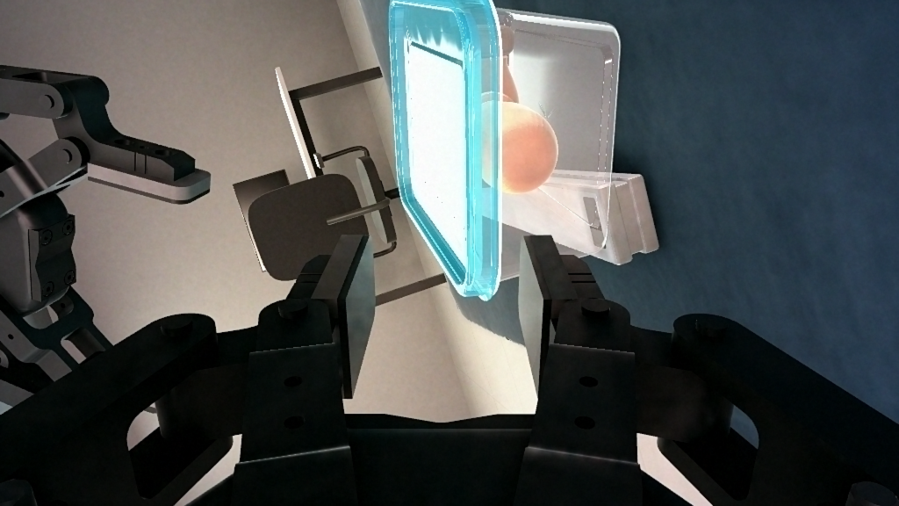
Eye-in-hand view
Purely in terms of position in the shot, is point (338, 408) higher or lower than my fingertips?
lower
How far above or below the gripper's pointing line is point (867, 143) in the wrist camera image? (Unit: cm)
3.1 up
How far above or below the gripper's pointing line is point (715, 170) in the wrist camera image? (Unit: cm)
1.0 up
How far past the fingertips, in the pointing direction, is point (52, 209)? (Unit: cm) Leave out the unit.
10.7
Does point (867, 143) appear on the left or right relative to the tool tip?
right
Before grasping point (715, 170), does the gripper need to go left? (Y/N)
N
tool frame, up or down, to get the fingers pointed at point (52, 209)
down
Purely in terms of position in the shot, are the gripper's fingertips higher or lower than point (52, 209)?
lower
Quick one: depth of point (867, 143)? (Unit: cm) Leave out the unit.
15.3
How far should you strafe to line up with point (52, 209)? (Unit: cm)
15.7 to the left
